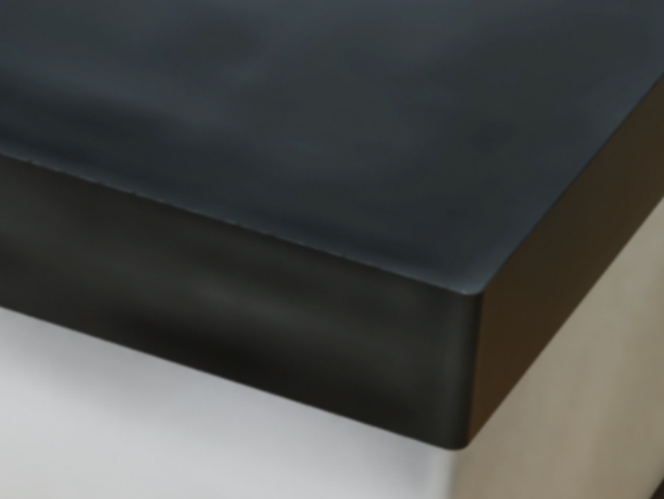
> Depth estimate for pixel (79, 319), please. Round it.
40 cm
> Determine the distance from pixel (8, 462) to pixel (79, 319). Round it.
3 cm
> Along the viewing direction, how far away is pixel (8, 462)? Round it.
42 cm
> Range to pixel (587, 86)? Round it.
41 cm
> In this photo, does pixel (19, 143) lie less than 17 cm from the point the shot was taken from? Reply YES or NO.
NO
> Compute the depth of pixel (59, 397) in camera coordinates. Round it.
41 cm
> So how far away from us is pixel (332, 481) in this picture? Round it.
40 cm
> What depth does the camera see pixel (63, 197) at? Round it.
39 cm
